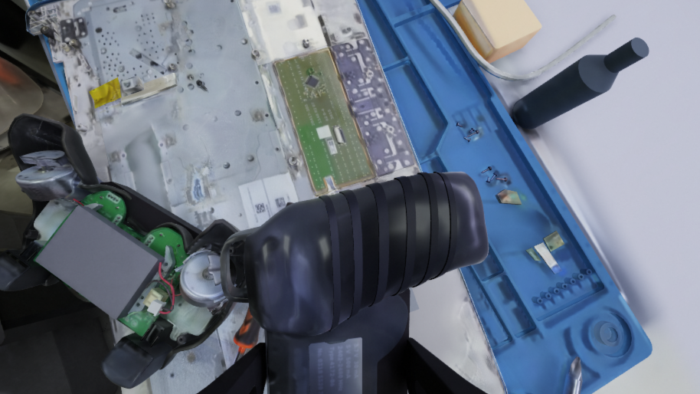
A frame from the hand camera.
Q1. How far would the fingers have to move in a straight line to touch the grey battery pack?
A1. I'd put it at 13.1 centimetres.

Q2. how far sideways is the white cable near (518, 77) from the tool tip
A2. From here, 14.0 centimetres to the right.

Q3. From the wrist camera view, is the dark bottle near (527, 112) on the gripper's left side? Write 1 for yes and 0 for no.
A3. 0

Q4. End effector frame, image vertical: up or down toward the white cable near (518, 77)?
A4. Move the hand up.

Q5. Tool tip moves 7 centimetres along its heading. Still short of the white cable near (518, 77) afterwards? Write 1 for yes and 0 for no.
A5. 1

